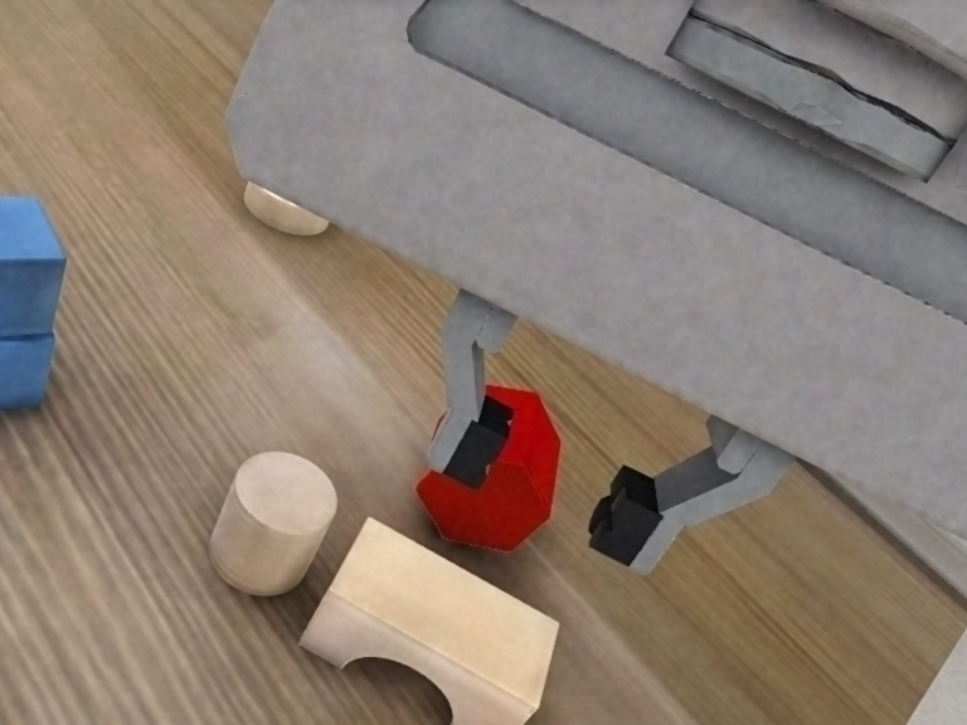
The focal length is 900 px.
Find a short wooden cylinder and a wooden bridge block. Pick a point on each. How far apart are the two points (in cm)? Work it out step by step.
Short wooden cylinder: pixel (283, 535), depth ≈ 23.4 cm
Wooden bridge block: pixel (416, 584), depth ≈ 23.9 cm
Offset across the image ≈ 3.7 cm
Depth offset = 23.9 - 23.4 = 0.5 cm
Distance = √(offset across the image² + depth offset²) = √(3.7² + 0.5²) = 3.7 cm
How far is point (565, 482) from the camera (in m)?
0.341
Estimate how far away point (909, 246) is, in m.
0.170
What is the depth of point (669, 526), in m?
0.205
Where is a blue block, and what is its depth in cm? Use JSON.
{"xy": [13, 385], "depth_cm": 26.1}
